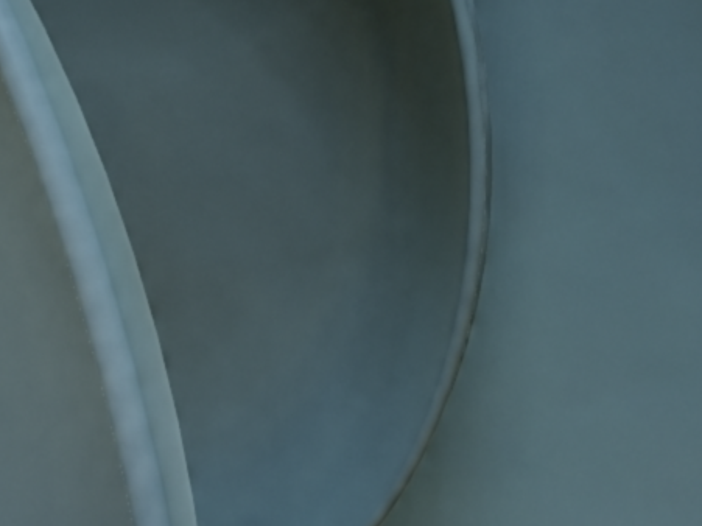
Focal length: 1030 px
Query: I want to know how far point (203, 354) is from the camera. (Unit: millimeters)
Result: Approx. 201 millimeters.
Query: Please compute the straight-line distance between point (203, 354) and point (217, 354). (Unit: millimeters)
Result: Approx. 4 millimeters.
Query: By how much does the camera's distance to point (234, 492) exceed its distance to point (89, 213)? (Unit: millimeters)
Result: Approx. 141 millimeters.
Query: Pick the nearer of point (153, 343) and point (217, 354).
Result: Point (153, 343).
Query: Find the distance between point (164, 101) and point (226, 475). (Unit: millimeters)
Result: Approx. 73 millimeters.
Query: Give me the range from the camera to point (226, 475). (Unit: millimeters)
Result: Approx. 198 millimeters.
